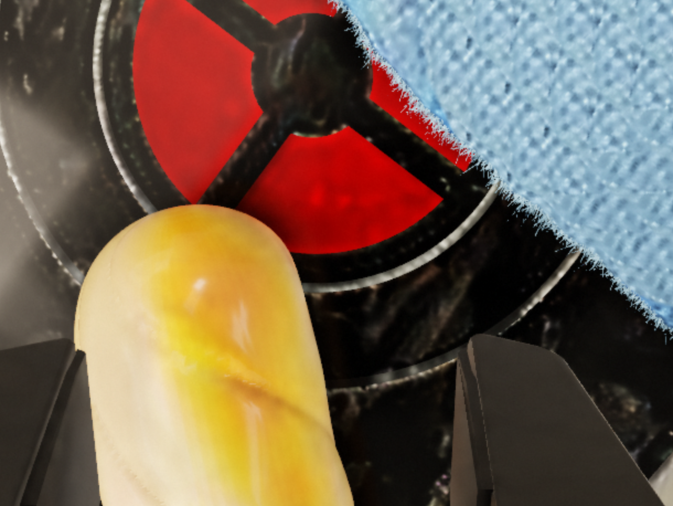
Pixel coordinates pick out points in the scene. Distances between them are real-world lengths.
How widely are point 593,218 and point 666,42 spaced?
0.025 metres

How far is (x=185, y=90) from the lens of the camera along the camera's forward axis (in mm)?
190

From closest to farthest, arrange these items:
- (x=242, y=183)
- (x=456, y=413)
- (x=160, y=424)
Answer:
(x=456, y=413), (x=160, y=424), (x=242, y=183)

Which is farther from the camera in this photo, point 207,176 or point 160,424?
point 207,176

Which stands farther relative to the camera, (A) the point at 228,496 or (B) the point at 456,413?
(A) the point at 228,496

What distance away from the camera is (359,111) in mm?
188

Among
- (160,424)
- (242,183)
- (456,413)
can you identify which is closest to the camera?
(456,413)

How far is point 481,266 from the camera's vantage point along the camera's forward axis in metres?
0.191

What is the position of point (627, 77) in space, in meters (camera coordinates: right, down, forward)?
(0.039, -0.023, 0.180)

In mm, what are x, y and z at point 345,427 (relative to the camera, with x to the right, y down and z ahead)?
(1, 26, 197)

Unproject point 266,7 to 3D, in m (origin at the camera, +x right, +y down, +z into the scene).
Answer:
(-0.010, -0.034, 0.187)

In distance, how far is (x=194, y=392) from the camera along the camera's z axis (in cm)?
16.8

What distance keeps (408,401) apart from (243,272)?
0.126 ft

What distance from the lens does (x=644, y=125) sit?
18.1 centimetres

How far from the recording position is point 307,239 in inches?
7.56

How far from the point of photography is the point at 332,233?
7.55 inches

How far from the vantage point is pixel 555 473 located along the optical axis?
113mm

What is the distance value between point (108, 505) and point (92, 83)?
59 millimetres

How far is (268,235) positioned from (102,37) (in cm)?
3.9

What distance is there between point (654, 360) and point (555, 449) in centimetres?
7.9

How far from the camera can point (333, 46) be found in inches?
7.37

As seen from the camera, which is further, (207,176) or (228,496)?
(207,176)

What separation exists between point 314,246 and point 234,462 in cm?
3.7
